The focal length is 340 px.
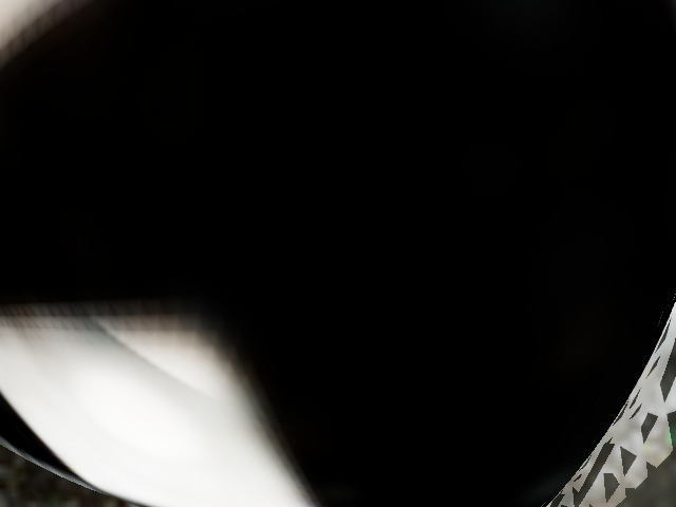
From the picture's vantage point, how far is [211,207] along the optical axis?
12.53 inches

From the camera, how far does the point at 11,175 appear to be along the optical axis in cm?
30.4

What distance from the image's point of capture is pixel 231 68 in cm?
25.6

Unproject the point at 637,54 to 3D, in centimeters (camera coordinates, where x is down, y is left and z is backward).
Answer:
(-20.9, -31.4, -21.1)

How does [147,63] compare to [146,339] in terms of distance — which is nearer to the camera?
[147,63]

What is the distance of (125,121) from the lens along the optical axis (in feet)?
0.912

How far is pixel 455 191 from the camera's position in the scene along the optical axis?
0.300 metres

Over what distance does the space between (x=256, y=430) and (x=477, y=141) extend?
51.6 centimetres

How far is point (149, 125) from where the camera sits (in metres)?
0.280

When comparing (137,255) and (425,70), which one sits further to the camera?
(137,255)

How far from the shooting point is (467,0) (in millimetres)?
218

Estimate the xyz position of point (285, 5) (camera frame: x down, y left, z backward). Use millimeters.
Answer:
(-208, 44, -230)

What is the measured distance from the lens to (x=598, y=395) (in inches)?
17.35

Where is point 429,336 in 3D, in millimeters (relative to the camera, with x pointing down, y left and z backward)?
(97, -107, -379)

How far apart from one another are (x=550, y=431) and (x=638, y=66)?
600 mm

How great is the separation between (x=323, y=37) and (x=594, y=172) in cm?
29.8

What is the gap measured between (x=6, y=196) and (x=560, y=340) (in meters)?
0.808

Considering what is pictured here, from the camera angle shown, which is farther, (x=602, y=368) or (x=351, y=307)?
(x=602, y=368)

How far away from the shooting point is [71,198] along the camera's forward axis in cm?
31.8

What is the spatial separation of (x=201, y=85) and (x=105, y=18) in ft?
0.475

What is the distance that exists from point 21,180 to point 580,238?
70.1 cm
